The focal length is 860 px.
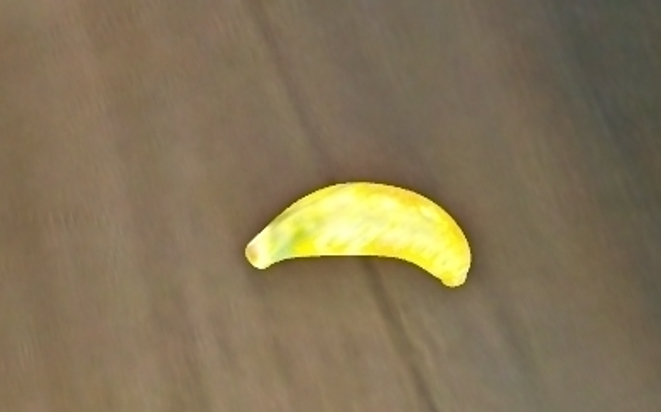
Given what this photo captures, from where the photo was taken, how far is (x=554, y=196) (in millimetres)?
296

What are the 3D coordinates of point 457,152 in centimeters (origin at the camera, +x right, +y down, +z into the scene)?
(4.4, -1.9, 30.0)

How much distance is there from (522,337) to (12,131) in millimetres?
191

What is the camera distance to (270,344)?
0.295 meters

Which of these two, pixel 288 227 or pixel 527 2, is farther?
pixel 527 2

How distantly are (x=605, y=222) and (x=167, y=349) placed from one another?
15.5 cm

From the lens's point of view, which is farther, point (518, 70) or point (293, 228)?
point (518, 70)

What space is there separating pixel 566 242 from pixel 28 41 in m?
0.203

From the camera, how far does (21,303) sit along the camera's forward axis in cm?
30.1

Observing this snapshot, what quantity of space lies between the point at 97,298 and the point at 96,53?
0.284ft

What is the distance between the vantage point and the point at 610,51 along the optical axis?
0.301 meters

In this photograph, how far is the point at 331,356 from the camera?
0.293 m

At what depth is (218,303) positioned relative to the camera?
29.8cm

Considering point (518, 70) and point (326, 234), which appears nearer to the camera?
point (326, 234)

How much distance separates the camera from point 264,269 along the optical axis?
29.8 centimetres

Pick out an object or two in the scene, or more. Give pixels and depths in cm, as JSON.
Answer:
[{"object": "yellow banana", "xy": [402, 220], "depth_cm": 27.5}]

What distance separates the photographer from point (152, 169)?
30.5cm

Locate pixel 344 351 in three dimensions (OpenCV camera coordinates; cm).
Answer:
(0.5, 4.9, 29.3)
